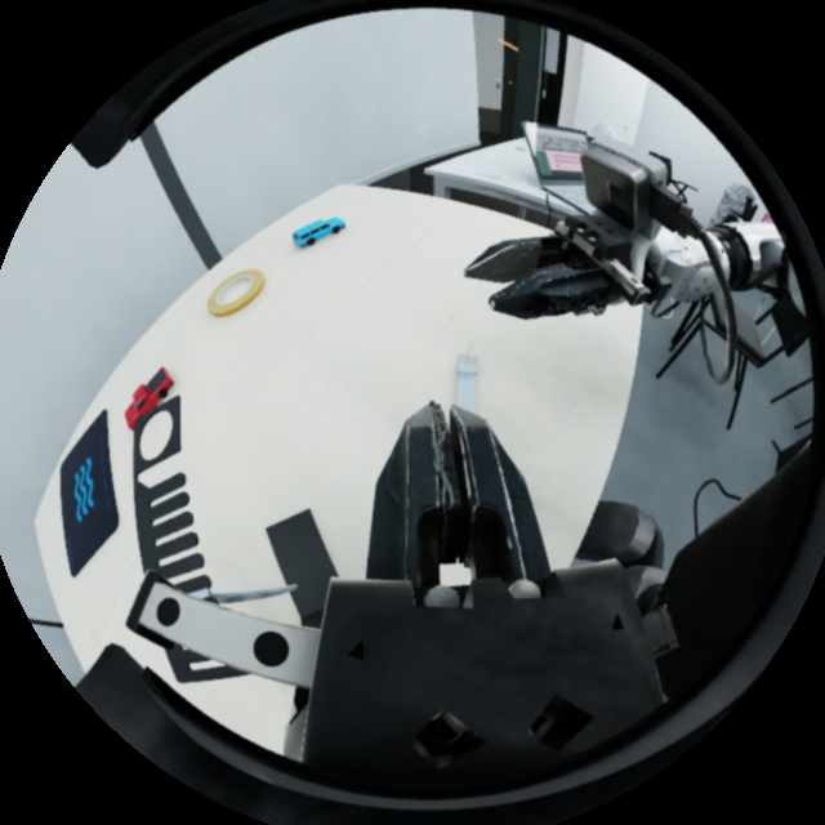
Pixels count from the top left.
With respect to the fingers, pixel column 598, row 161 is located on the right.
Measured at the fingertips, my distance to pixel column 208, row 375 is 40 cm.
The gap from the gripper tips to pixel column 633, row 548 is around 39 cm.
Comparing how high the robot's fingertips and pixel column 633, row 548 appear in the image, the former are higher.
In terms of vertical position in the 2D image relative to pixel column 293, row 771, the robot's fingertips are further up.
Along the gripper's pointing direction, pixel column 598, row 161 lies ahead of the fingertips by 7 cm.
